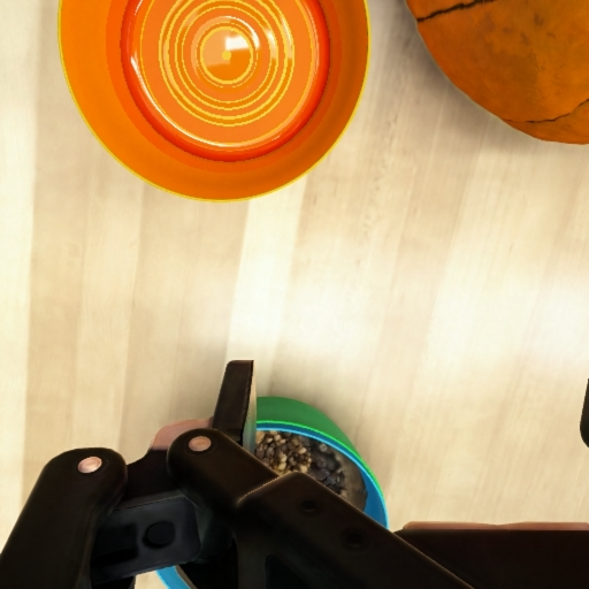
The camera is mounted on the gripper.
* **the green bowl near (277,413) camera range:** 29.0 cm
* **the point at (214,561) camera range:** 11.1 cm
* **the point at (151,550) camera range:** 10.4 cm
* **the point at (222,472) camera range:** 9.9 cm
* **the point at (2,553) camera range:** 8.1 cm
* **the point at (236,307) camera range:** 31.1 cm
